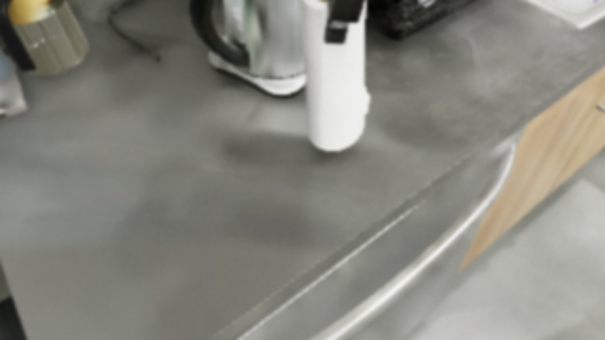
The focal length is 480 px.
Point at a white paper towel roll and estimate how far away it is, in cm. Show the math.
Location: (329, 76)
Edges: (304, 64), (362, 63)
Span in pixels = sqrt((362 - 304)**2 + (64 - 63)**2) = 58 px
Actual span ~ 6.4 cm
Distance = focal length * actual span / span in pixels = 480 * 6.4 / 58 = 53.0 cm
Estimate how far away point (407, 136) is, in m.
0.659
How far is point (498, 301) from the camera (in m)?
1.365
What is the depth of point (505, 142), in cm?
71.8
